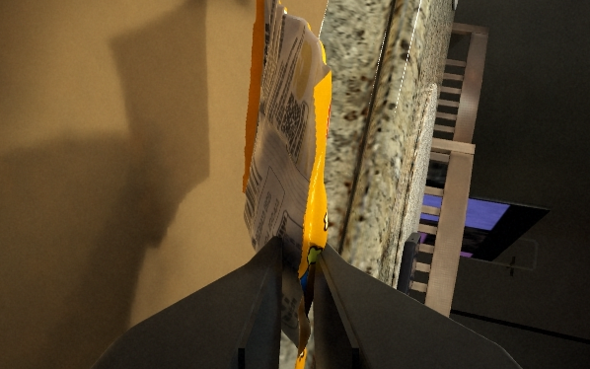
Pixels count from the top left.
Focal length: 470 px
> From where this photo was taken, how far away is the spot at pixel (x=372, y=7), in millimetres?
458 millimetres
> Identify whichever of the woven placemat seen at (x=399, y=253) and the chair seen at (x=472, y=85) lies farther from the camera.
the chair
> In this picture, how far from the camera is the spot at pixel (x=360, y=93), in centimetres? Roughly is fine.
43 centimetres
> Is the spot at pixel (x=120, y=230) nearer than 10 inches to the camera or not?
yes
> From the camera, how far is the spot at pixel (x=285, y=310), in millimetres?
141 millimetres
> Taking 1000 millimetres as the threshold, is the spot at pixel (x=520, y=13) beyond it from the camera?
yes
